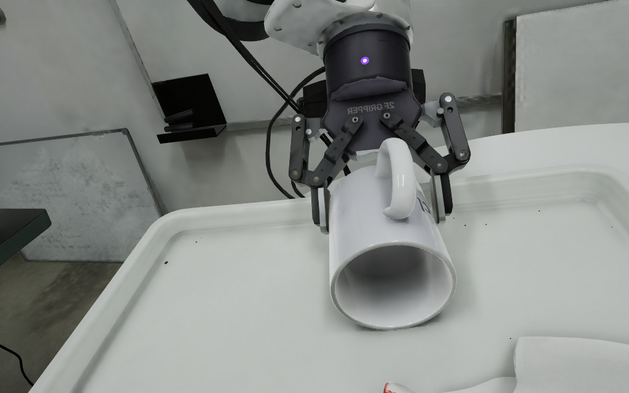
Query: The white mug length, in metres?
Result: 0.122
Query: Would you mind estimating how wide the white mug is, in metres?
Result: 0.077
